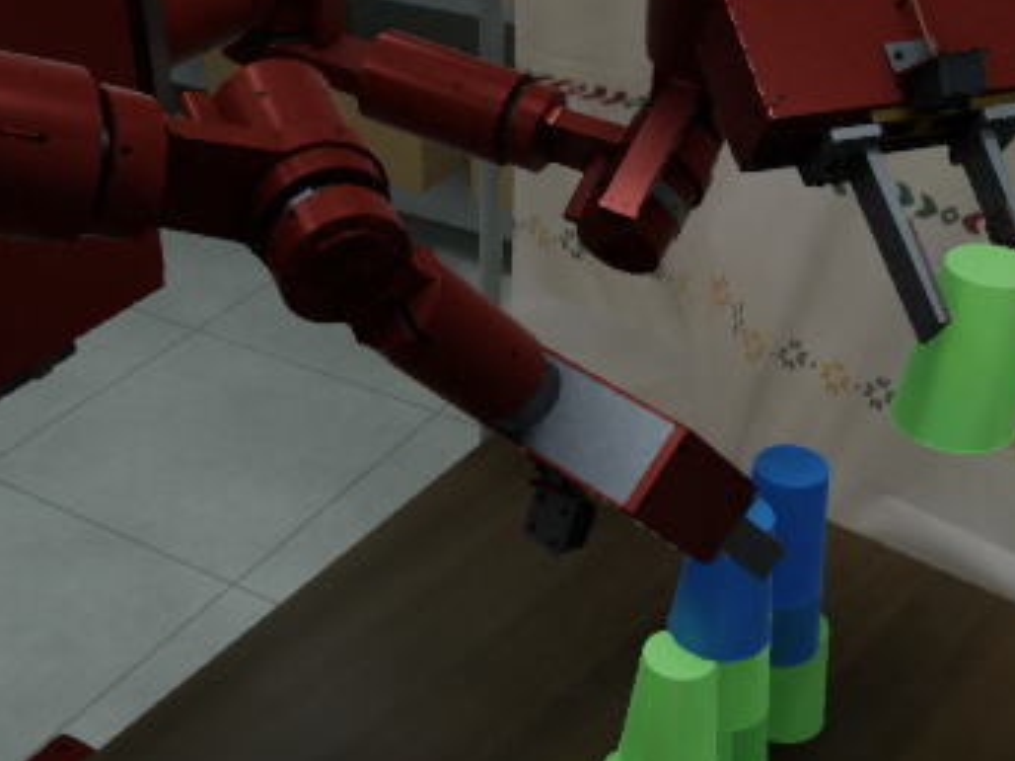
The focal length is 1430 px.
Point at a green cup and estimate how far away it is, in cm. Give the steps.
Pixel: (957, 416)
Opposite edges: (945, 452), (983, 243)
Apparent size = √((983 - 945)² + (452 - 243)²) = 212 px
Real size ≈ 9.7 cm
Depth = focal length · real size / apparent size = 1430 · 9.7 / 212 = 65.4 cm
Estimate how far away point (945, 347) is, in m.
0.65
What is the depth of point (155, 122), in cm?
48.0
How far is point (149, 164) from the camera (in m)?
0.48
